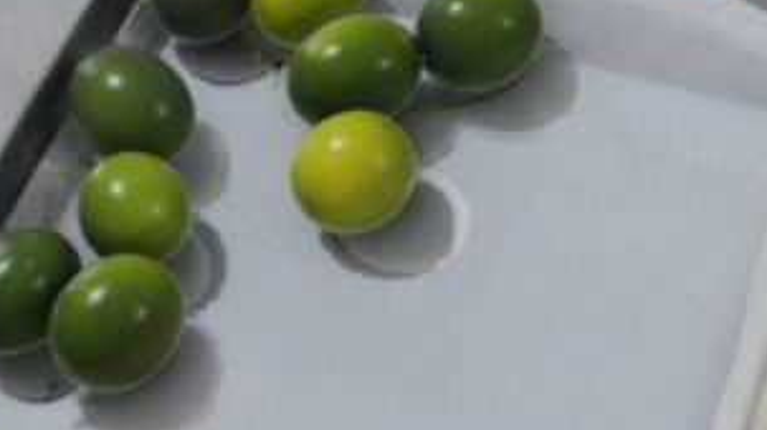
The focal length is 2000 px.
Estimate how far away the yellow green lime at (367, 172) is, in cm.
80.6
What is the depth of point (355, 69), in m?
0.827
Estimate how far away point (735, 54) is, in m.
0.822
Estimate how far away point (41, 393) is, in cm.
84.4
